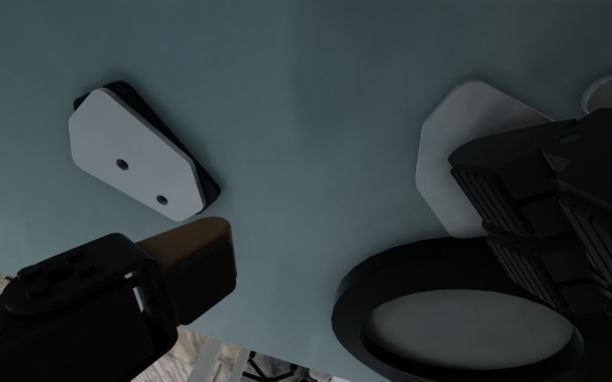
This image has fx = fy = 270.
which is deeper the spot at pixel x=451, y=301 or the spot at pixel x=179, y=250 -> It's the spot at pixel x=451, y=301.
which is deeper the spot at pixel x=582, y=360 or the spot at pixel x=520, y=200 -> It's the spot at pixel x=582, y=360.
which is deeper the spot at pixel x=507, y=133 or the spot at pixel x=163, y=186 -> It's the spot at pixel x=163, y=186.
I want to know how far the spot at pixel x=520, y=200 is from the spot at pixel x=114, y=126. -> About 15.0 cm, straight-line.
